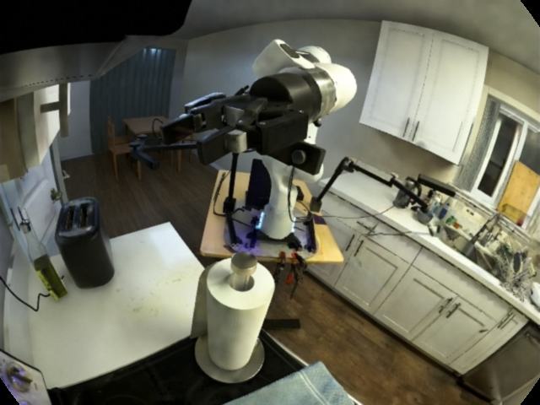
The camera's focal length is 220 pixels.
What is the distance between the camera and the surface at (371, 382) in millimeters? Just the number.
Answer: 1075
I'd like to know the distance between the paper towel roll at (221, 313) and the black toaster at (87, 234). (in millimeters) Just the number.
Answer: 436
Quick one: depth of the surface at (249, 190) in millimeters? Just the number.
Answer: 1172
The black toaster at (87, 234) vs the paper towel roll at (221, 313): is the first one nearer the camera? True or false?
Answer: false
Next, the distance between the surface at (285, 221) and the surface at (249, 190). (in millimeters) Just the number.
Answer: 321
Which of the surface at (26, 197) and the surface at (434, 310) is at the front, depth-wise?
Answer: surface at (26, 197)
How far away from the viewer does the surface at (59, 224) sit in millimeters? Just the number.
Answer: 419
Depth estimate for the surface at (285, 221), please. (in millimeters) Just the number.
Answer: 947
